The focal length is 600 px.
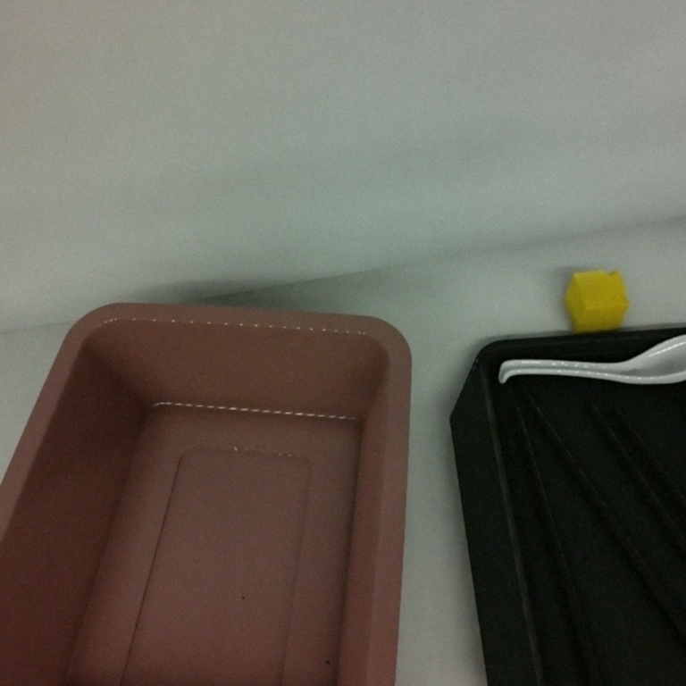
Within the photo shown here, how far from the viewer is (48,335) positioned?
50.0 cm

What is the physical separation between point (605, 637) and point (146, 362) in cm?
34.3

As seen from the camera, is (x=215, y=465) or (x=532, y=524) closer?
(x=532, y=524)

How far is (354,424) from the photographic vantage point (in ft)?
1.432

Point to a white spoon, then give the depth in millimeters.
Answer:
(673,366), 438 millimeters

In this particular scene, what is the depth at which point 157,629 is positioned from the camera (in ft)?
1.230

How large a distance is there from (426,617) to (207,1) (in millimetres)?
371

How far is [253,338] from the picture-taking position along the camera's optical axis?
394mm

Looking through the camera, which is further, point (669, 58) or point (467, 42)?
point (669, 58)

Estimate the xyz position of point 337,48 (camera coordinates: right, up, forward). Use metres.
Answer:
(-0.003, 0.167, 0.339)

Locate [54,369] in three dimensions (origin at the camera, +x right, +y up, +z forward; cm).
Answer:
(-18.2, -1.7, 37.8)

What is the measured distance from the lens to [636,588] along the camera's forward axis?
368 millimetres

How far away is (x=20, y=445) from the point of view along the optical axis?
352 millimetres

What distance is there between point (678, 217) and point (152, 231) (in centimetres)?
44.1

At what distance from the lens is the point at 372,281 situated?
19.96 inches

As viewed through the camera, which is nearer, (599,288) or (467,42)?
(467,42)

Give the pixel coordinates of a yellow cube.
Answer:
[591, 313]

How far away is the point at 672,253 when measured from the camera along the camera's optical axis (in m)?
0.502

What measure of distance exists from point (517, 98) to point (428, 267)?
0.160 metres
